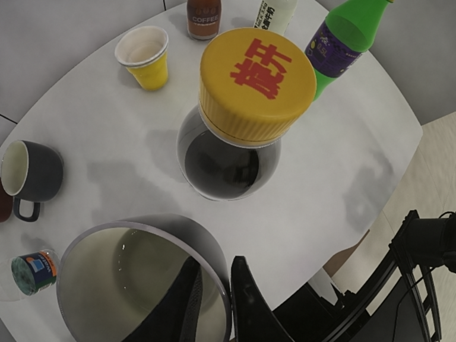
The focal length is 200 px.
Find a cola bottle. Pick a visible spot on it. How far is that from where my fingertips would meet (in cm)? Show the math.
Where the fingertips would meet: at (216, 268), depth: about 9.2 cm
Cola bottle: at (203, 162), depth: about 8.6 cm
Ahead = object depth - fingertip depth = 8.6 - 9.2 = -0.6 cm
Right of the fingertips: about -0.5 cm
Down from the fingertips: about -5.2 cm
Total distance = sqrt(ahead^2 + right^2 + down^2) = sqrt((-0.6)^2 + (-0.5)^2 + (-5.2)^2) = 5.3 cm
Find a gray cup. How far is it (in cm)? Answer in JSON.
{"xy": [31, 162], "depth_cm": 17.7}
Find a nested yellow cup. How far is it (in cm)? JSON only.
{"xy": [155, 41], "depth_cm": 24.2}
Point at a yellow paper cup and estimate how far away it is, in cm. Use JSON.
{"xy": [156, 72], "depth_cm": 24.8}
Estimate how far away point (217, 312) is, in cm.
10.7
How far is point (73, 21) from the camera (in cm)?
20.3
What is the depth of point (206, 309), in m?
0.130
